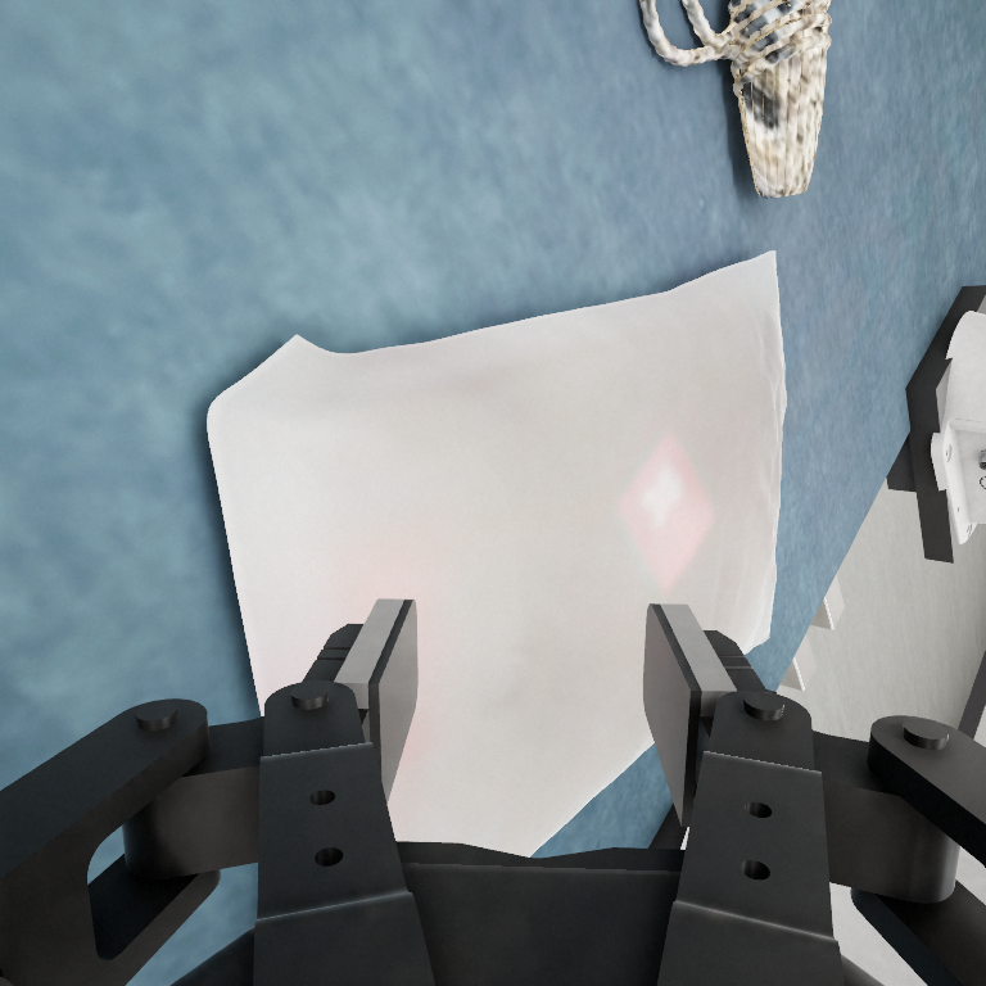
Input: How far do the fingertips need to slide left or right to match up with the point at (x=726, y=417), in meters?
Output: Just about 0.090 meters to the right.
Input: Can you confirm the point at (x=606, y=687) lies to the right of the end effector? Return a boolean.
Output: True
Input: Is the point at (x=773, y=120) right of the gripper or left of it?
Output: Confirmed: right.
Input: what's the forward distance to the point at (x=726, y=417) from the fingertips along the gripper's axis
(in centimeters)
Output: It's 23.4 centimeters.
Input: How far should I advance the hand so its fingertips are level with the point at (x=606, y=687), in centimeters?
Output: The point at (x=606, y=687): 15.7 centimeters.
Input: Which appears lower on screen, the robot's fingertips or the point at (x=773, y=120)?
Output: The robot's fingertips are lower in the photo.
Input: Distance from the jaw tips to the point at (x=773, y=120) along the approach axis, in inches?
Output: Approx. 12.4 inches.
